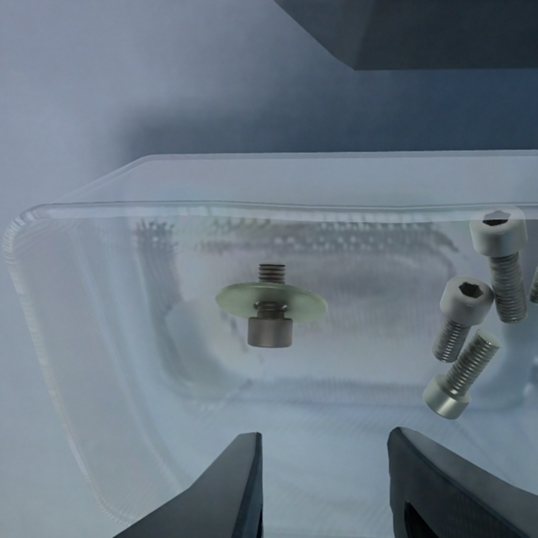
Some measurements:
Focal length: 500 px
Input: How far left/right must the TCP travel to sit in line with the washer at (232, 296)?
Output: Just about 22 mm to the left.
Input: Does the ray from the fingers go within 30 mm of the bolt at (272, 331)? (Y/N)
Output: Y
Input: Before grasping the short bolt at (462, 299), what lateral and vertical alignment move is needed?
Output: 41 mm to the right and 20 mm up.
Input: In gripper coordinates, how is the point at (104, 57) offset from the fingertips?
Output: 53 mm to the left, 82 mm up and 47 mm forward to reach the point at (104, 57).
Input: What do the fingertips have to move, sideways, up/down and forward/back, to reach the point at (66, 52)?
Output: You'd move 63 mm to the left, 83 mm up and 48 mm forward.
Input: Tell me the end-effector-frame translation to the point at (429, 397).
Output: The hand-frame displacement from the fingertips to the point at (429, 397) is 39 mm to the right, 17 mm down and 51 mm forward.
